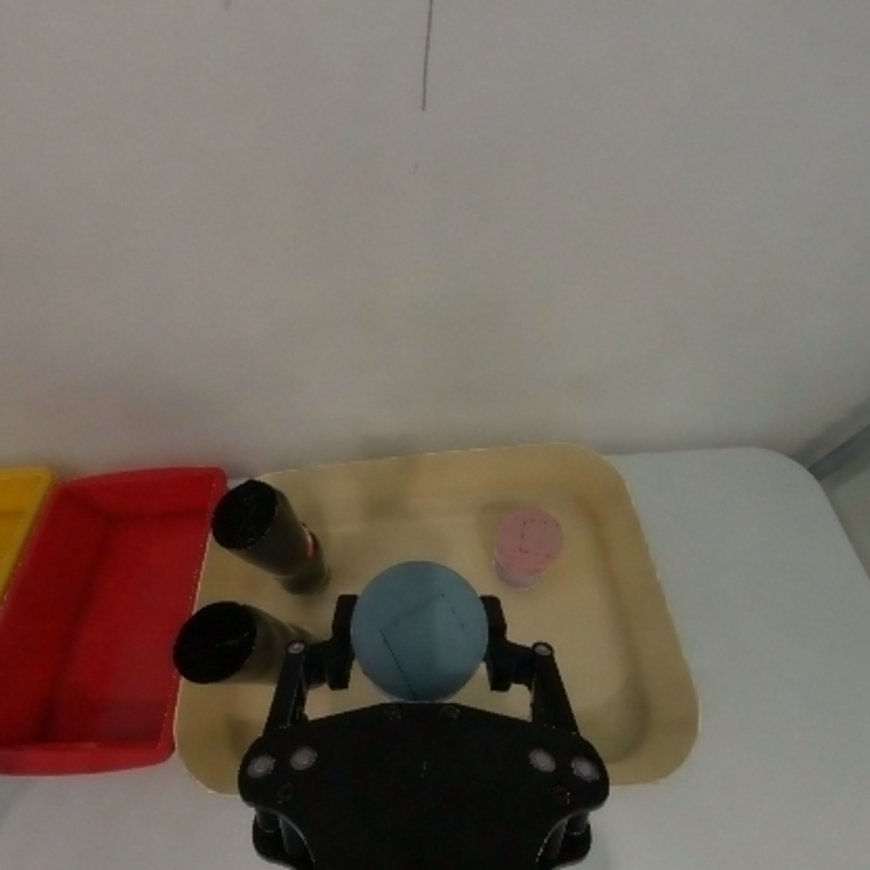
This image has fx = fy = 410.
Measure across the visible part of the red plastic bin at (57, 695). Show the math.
True span ≈ 25.1 cm
Opposite edges: (51, 775), (116, 471)
Apparent span = √((116 - 51)² + (775 - 471)²) = 311 px
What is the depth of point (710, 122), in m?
0.190
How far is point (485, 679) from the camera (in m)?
0.346
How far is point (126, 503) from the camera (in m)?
0.442
